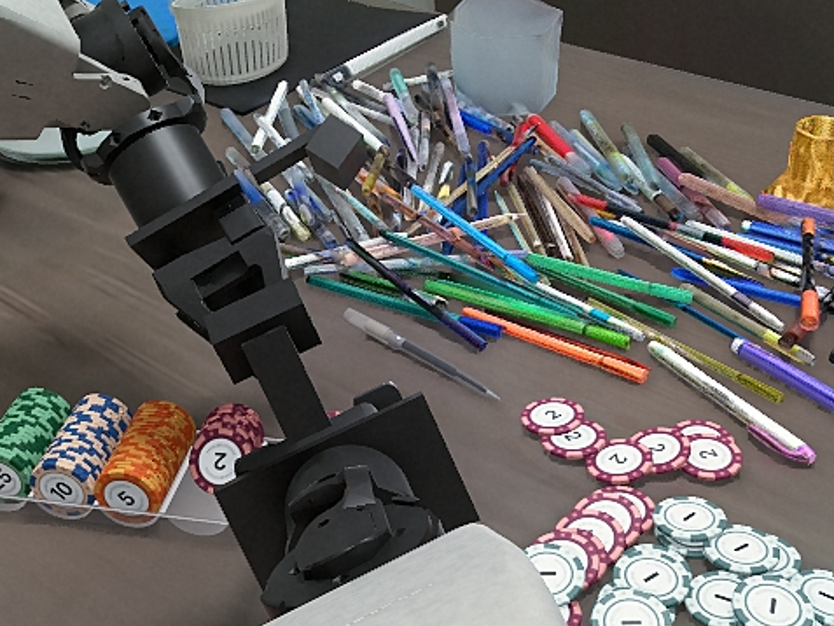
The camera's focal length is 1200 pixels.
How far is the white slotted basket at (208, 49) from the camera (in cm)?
124.4
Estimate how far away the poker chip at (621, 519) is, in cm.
67.5
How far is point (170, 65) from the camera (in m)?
0.694
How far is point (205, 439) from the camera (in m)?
0.712
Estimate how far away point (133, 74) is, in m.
0.675
